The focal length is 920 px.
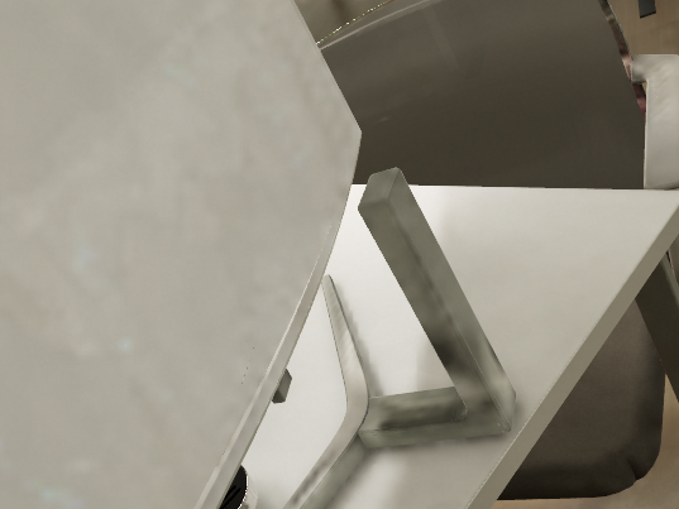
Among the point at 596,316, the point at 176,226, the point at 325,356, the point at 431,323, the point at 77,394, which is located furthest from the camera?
the point at 325,356

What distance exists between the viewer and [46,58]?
1.705 feet

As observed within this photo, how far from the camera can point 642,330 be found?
3.647 ft

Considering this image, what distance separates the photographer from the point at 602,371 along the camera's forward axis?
3.567 ft

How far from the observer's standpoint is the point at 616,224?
2.773ft

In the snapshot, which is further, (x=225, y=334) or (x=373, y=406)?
(x=373, y=406)

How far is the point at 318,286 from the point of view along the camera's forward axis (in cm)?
78.7

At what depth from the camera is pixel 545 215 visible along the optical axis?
909mm

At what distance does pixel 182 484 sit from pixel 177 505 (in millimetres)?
12

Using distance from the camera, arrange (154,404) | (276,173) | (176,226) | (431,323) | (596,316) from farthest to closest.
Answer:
(596,316), (276,173), (431,323), (176,226), (154,404)

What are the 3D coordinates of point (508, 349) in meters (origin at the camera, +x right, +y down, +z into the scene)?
(0.139, 0.078, 0.776)

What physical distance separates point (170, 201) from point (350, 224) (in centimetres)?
52.1

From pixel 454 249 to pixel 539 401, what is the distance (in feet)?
0.829

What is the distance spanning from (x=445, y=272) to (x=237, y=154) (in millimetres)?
169

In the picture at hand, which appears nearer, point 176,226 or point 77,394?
point 77,394

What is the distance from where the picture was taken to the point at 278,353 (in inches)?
27.80

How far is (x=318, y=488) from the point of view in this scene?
2.359 ft

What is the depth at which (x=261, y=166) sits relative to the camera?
67.8 cm

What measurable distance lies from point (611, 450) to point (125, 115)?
668 mm

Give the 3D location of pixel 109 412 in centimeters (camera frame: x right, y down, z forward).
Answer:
(-12.7, 8.7, 50.8)

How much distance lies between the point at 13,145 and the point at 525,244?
535 millimetres

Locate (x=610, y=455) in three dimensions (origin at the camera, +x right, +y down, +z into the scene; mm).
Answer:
(280, 208, 988)

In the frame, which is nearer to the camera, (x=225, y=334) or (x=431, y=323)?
(x=225, y=334)
